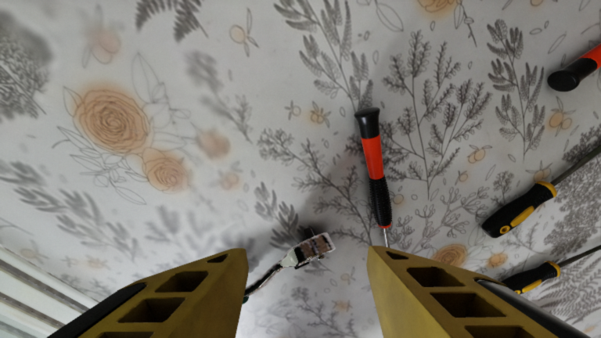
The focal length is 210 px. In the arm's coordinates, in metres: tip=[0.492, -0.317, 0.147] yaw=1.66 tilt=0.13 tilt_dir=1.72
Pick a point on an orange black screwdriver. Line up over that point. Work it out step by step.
Orange black screwdriver: at (577, 71)
Where the gripper would land: (293, 183)
Offset right in the image ≈ 0.180 m
Offset up in the image ≈ 0.068 m
Image right, in the arm's axes = (cos(yaw), sin(yaw)) = (cos(1.66), sin(1.66)) = (-0.089, 0.996)
Image up, in the arm's axes = (-sin(yaw), cos(yaw)) = (-0.996, -0.089)
Move = offset right · image right + offset up · image up = 0.180 · (-0.089, 0.996) + 0.068 · (-0.996, -0.089) = (-0.084, 0.173) m
Goal = tip + move = (0.492, -0.317) + (-0.084, 0.173) = (0.408, -0.144) m
Distance to move = √((-0.084)² + 0.173²) = 0.192 m
Lined up before moving (within 0.02 m)? 0.192 ≥ 0.02, so no
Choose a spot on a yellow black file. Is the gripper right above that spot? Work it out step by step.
Yellow black file: at (505, 220)
Where the gripper would land: (293, 183)
Offset right in the image ≈ 0.173 m
Offset up in the image ≈ -0.044 m
Image right, in the arm's axes = (cos(yaw), sin(yaw)) = (cos(1.66), sin(1.66)) = (-0.089, 0.996)
Image up, in the arm's axes = (-sin(yaw), cos(yaw)) = (-0.996, -0.089)
Move = offset right · image right + offset up · image up = 0.173 · (-0.089, 0.996) + (-0.044) · (-0.996, -0.089) = (0.028, 0.176) m
Goal = tip + move = (0.492, -0.317) + (0.028, 0.176) = (0.520, -0.141) m
Distance to move = √(0.028² + 0.176²) = 0.178 m
Lined up (within 0.02 m)? 0.178 ≥ 0.02, so no
